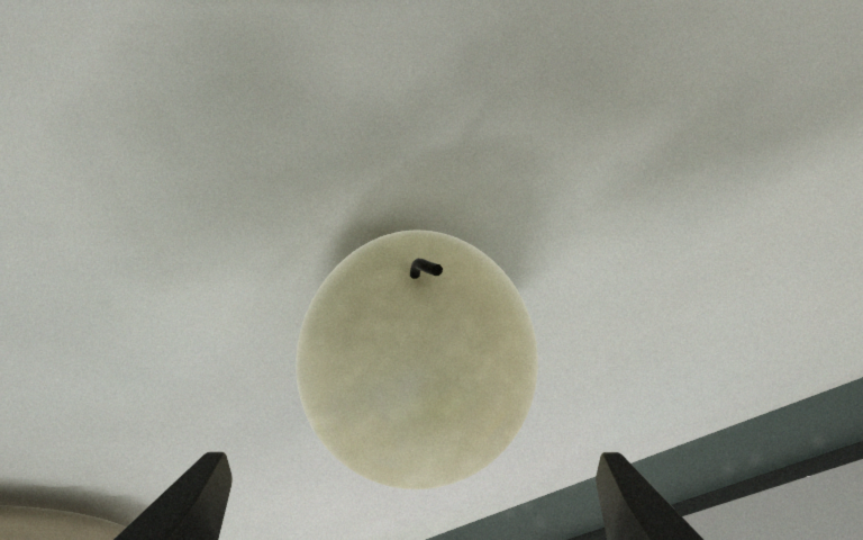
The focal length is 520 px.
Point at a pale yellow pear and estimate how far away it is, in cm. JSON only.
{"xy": [423, 377], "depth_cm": 12.4}
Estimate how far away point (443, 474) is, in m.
0.141
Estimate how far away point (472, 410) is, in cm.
13.0
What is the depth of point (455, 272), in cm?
13.0
